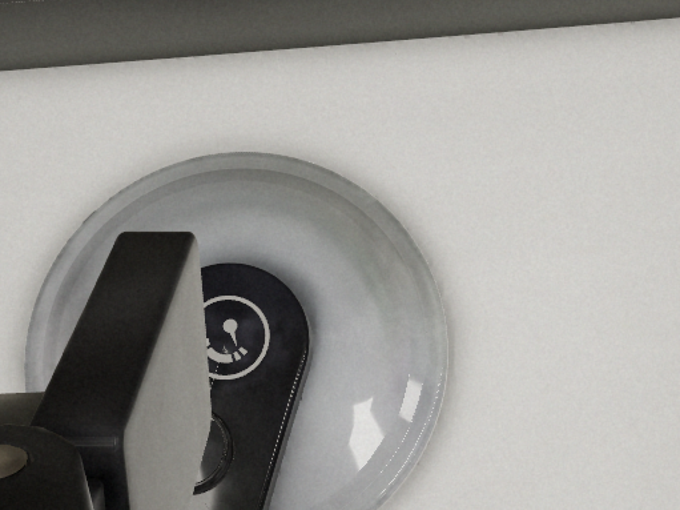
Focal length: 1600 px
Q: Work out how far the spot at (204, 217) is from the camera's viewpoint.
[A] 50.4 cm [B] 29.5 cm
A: A
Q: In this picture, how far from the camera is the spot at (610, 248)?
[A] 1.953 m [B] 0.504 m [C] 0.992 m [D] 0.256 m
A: B
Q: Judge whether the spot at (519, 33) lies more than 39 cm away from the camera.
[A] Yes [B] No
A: A
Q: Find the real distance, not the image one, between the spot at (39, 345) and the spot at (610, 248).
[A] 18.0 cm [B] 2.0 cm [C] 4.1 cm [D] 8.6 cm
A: A
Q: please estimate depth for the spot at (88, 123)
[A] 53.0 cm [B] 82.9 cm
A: A
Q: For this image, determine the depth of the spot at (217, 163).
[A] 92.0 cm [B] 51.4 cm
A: B
